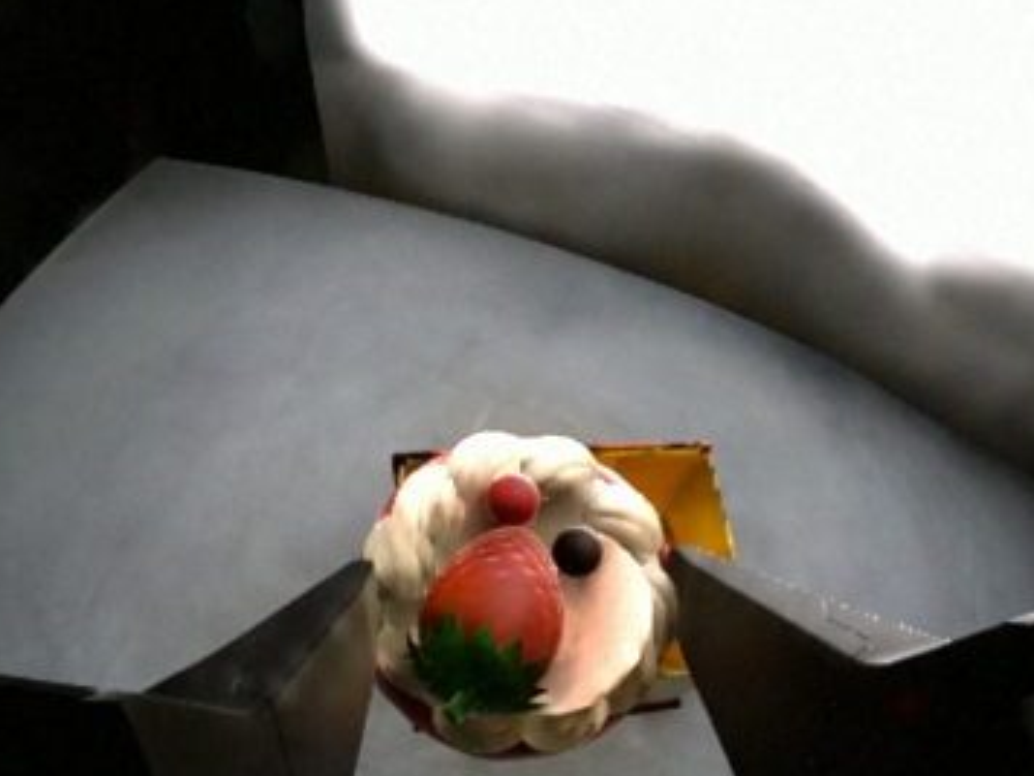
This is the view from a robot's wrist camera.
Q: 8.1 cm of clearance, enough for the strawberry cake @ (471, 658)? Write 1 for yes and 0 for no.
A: 1
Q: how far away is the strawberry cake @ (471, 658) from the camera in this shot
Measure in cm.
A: It's roughly 7.8 cm from the lens.
